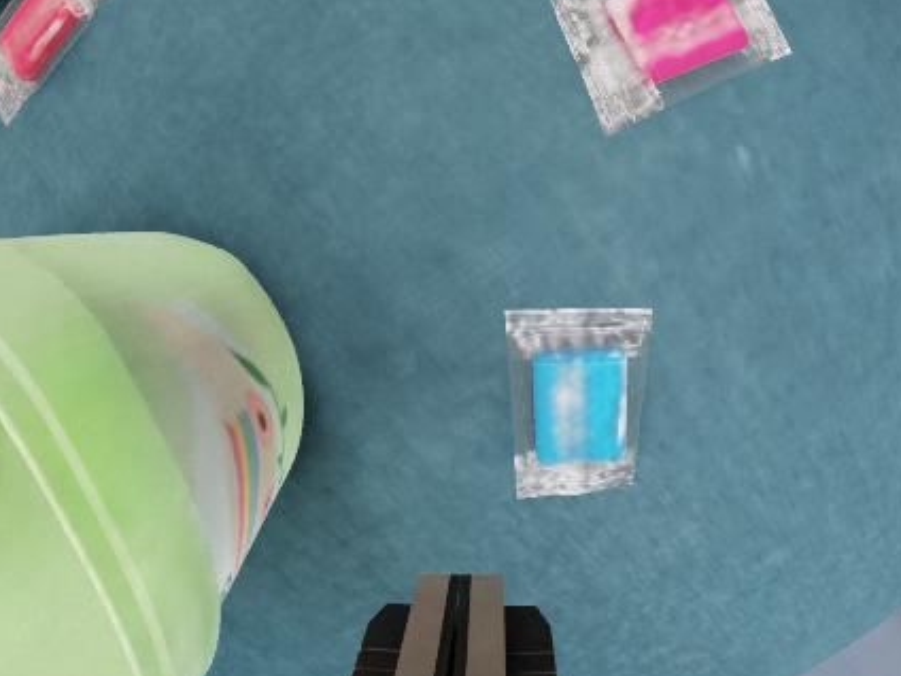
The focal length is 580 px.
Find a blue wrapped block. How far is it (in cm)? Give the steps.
Location: (591, 383)
Opposite edges: (512, 405), (643, 399)
Size in pixels = sqrt((643 - 512)^2 + (405 - 399)^2) = 131 px
Real size ≈ 4.2 cm
Distance from the camera = focal length * real size / size in pixels = 580 * 4.2 / 131 = 18.6 cm
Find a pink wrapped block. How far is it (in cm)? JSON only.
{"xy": [651, 11], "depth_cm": 13.8}
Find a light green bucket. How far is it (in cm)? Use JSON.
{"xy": [11, 558], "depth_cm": 14.8}
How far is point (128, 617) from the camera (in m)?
0.078
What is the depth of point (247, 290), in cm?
16.7
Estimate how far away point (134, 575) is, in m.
0.080
